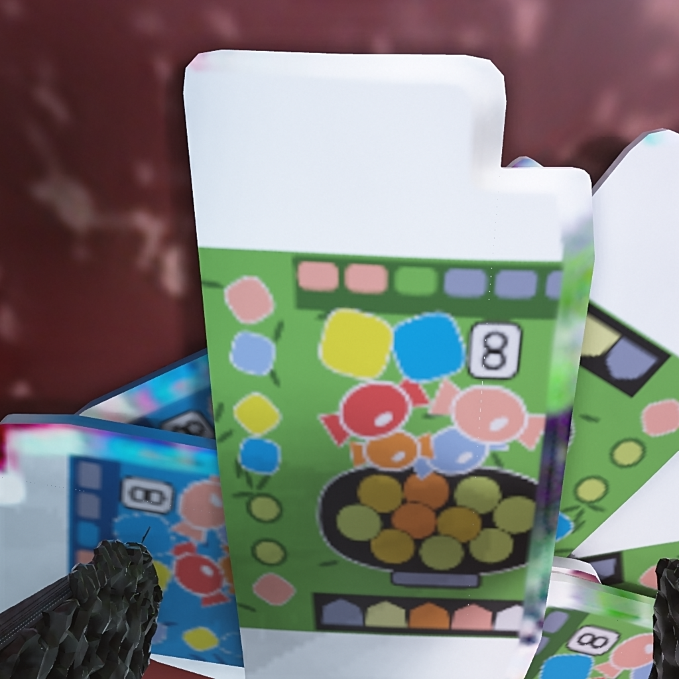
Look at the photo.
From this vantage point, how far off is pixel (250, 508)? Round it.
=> 11 cm
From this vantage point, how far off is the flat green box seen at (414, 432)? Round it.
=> 10 cm
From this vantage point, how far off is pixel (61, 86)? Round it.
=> 9 cm
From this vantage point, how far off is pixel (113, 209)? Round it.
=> 10 cm
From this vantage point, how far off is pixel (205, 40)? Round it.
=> 9 cm
